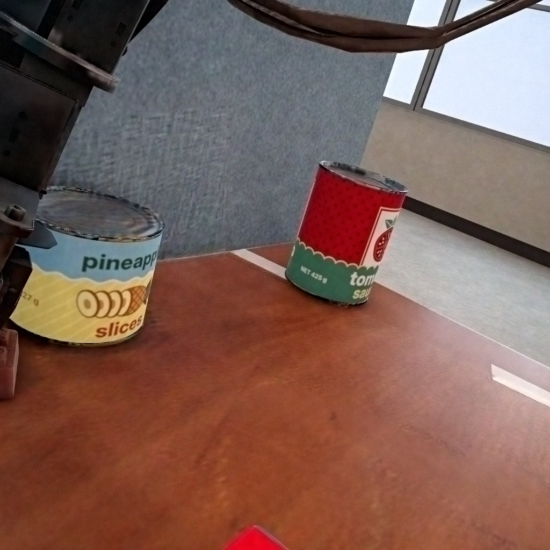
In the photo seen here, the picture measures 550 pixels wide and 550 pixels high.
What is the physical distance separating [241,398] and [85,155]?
0.149 metres

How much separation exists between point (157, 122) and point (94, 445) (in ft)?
0.630

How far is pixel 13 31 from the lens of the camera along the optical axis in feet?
0.533

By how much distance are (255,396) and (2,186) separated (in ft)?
0.441

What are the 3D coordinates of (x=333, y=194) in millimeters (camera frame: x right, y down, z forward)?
(36, -51, 361)

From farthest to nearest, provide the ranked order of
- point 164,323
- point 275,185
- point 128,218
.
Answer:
point 275,185
point 164,323
point 128,218

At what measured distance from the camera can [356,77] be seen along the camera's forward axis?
0.468 metres

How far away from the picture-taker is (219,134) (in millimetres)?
368

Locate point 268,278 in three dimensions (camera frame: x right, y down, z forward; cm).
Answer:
(-0.4, 0.2, 39.1)

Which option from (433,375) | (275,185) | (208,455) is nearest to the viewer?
(208,455)

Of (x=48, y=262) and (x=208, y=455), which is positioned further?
(x=48, y=262)

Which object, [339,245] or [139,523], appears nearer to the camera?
[139,523]

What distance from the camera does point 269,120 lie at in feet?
1.319

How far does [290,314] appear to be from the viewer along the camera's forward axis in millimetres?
345

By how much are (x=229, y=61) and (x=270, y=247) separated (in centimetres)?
15.4

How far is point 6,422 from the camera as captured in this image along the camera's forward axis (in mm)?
195

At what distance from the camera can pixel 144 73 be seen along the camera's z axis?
303mm

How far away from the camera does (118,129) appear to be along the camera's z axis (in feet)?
1.000

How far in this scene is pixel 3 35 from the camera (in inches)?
6.54

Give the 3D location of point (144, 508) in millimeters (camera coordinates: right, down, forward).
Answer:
(-40, 72, 177)

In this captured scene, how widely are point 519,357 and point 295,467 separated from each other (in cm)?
22.9

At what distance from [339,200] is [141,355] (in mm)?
165

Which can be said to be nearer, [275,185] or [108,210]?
[108,210]
